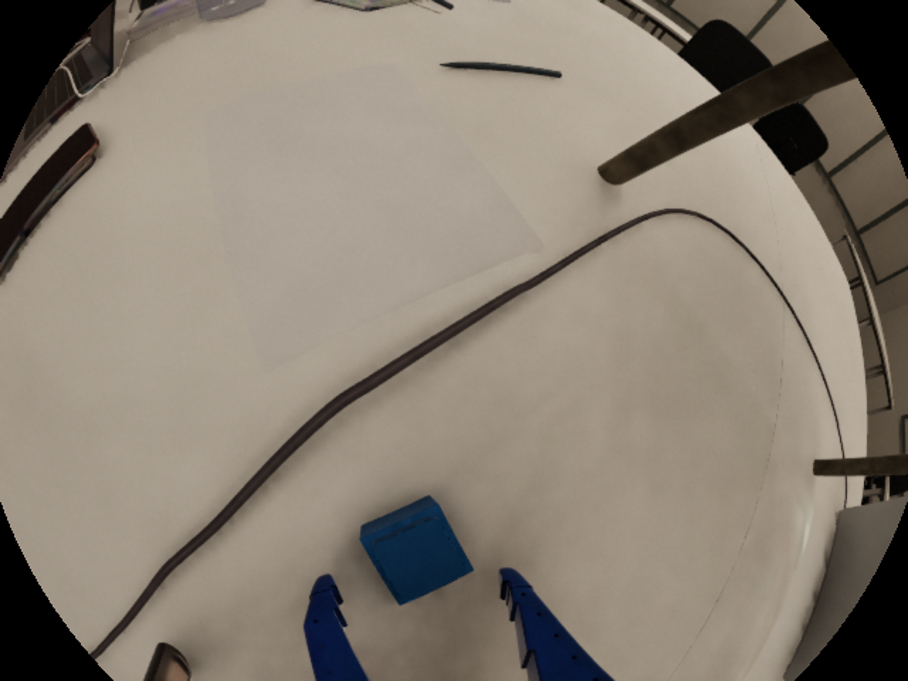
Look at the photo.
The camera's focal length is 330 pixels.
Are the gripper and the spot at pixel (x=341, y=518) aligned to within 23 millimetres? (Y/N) N
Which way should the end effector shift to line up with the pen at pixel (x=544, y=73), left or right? right
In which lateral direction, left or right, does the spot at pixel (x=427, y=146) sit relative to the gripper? left
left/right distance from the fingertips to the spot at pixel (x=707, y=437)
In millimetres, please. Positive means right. 169
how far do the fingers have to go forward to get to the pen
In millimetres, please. 218
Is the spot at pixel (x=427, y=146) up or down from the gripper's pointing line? up
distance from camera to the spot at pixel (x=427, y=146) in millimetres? 182
